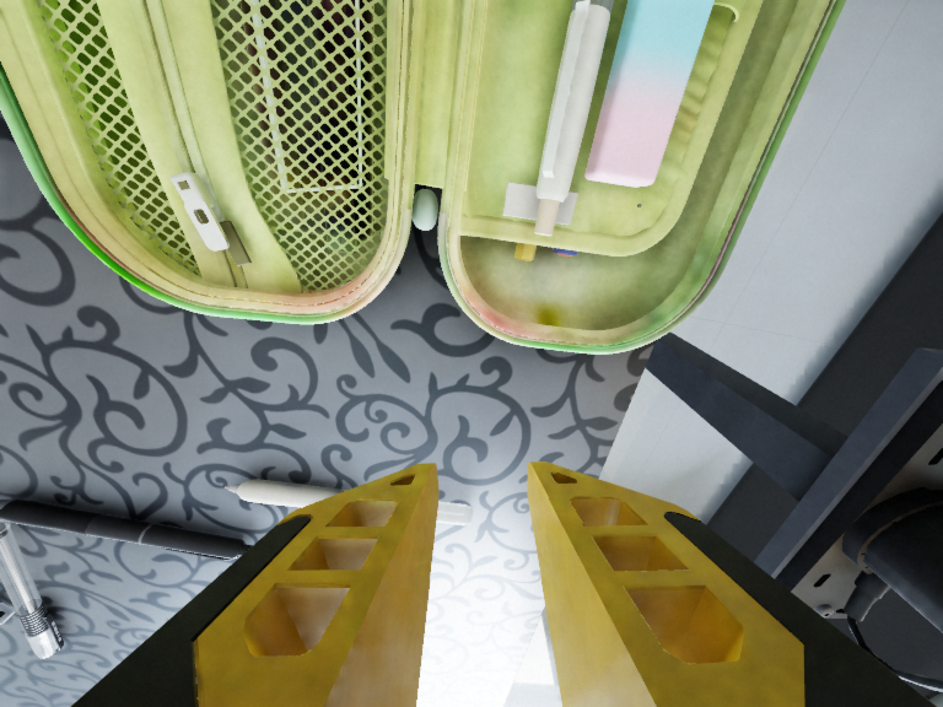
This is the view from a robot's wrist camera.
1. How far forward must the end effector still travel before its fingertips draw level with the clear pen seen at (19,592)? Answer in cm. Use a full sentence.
The remaining forward travel before the fingers are even with the clear pen seen at (19,592) is 5.0 cm.
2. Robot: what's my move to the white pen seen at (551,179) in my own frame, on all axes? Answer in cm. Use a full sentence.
In the tool frame, the white pen seen at (551,179) is offset from the fingertips by 2.2 cm right, 7.9 cm up and 4.3 cm forward.
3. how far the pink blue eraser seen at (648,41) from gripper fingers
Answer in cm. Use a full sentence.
The separation between the fingertips and the pink blue eraser seen at (648,41) measures 12.7 cm.
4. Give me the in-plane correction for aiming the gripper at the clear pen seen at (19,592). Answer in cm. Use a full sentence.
Aiming the tool tip at the clear pen seen at (19,592) without moving forward requires 30.0 cm left and 15.7 cm down.
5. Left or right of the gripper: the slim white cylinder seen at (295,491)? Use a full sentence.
With the gripper as reference, the slim white cylinder seen at (295,491) sits to the left.
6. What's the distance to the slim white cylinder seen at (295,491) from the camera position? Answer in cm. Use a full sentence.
The slim white cylinder seen at (295,491) has a depth from the camera of 17.3 cm.
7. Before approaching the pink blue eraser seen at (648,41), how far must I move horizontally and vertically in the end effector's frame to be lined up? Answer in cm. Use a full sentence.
To center the pink blue eraser seen at (648,41) on the tool axis, the gripper moves 4.4 cm right and 11.1 cm up.
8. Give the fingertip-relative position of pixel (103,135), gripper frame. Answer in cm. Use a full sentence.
For the tool tip to get to pixel (103,135), move it 10.5 cm left, 8.9 cm up and 3.5 cm forward.
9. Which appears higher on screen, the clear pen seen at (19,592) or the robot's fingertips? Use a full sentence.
The robot's fingertips are higher in the frame.
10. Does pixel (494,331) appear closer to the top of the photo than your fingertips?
Yes.
